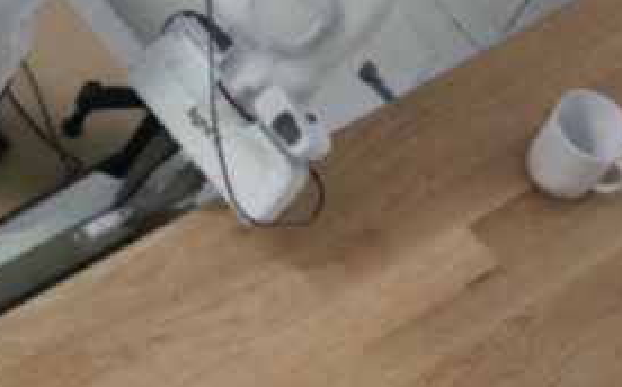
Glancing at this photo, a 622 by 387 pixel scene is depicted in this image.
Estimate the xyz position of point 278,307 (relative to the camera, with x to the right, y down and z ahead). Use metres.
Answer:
(-0.030, 0.106, 3.299)

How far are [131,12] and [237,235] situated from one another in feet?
3.517

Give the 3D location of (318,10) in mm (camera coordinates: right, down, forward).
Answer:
(7, -165, 3182)

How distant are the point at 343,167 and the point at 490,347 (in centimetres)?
22.7

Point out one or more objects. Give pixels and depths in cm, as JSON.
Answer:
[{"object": "white cup", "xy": [582, 142], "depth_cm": 353.6}]

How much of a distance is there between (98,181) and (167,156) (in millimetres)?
859

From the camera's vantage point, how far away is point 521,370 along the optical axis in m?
3.371

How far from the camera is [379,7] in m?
3.221

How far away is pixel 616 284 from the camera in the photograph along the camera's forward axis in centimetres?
347.8

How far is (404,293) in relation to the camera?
11.047 feet

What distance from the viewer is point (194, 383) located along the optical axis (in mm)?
3213

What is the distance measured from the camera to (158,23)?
4327mm

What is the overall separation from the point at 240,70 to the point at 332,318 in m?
0.256

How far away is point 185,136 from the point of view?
3289mm

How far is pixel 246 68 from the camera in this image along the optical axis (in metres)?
3.241
